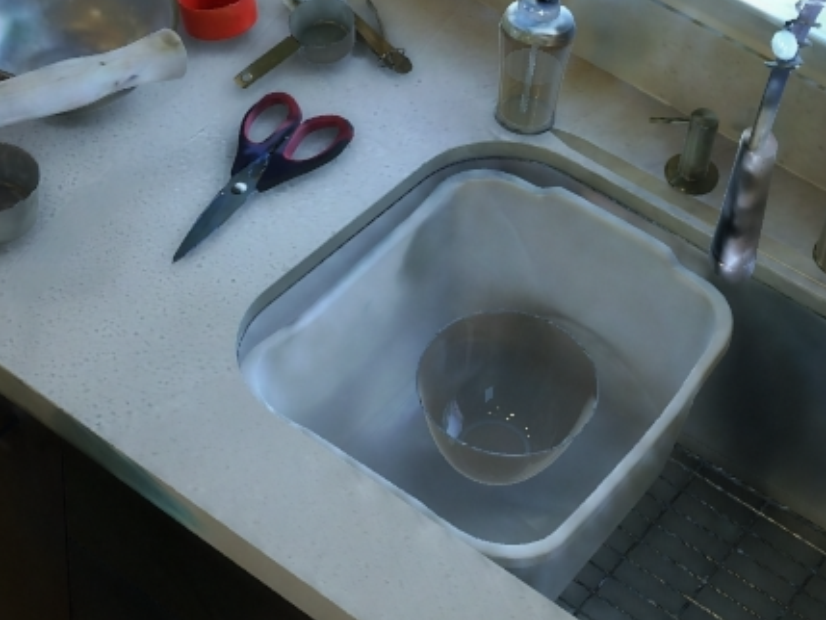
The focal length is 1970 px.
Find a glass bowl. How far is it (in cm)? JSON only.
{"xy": [466, 370], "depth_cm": 181.4}
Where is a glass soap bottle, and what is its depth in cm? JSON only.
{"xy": [543, 62], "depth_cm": 173.9}
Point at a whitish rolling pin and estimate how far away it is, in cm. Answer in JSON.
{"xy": [22, 95], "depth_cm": 148.3}
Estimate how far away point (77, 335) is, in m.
1.550
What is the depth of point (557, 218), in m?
1.779
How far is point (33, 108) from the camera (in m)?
1.490
